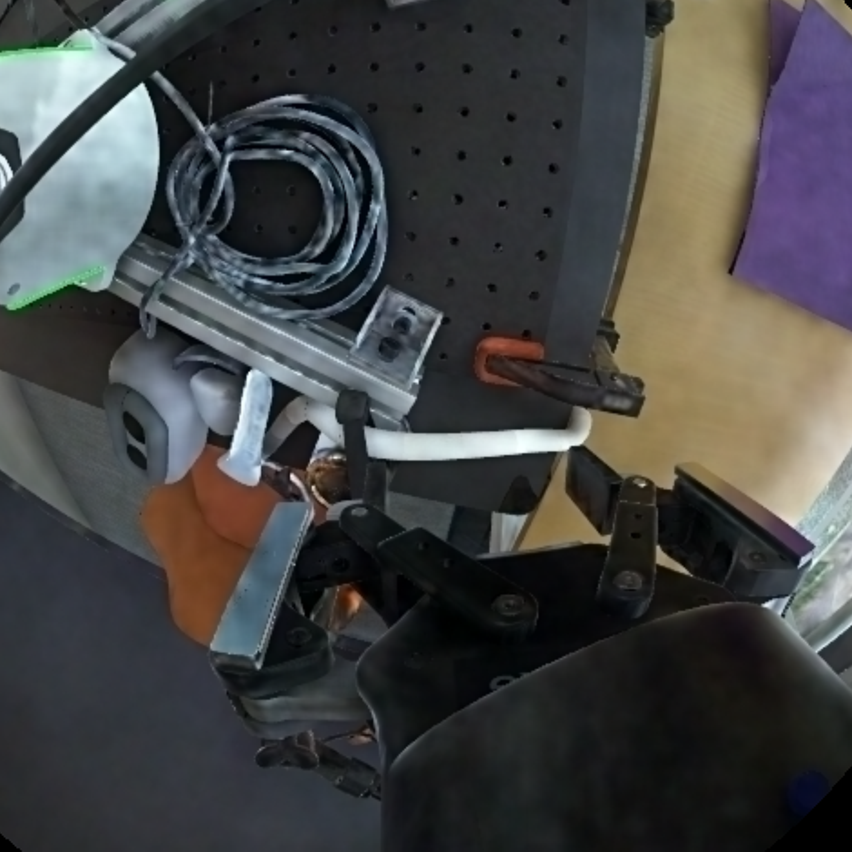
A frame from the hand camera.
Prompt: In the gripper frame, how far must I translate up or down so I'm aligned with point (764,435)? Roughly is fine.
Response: In gripper coordinates, the vertical correction needed to align with point (764,435) is 6 cm down.

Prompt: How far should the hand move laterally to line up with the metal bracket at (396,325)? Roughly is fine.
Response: 3 cm left to line up with the metal bracket at (396,325).

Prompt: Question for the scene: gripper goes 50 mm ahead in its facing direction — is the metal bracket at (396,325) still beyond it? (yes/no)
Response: yes

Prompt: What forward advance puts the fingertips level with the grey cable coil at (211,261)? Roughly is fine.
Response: About 9 cm along the axis.

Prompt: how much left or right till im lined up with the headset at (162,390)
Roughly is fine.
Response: Looks like 21 cm left.

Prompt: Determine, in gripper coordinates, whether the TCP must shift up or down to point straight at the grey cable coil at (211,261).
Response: To aim directly at the grey cable coil at (211,261), the end effector must shift, in its own frame, up.

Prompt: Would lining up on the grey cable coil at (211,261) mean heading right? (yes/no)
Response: no

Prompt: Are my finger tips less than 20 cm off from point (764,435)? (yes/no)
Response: no

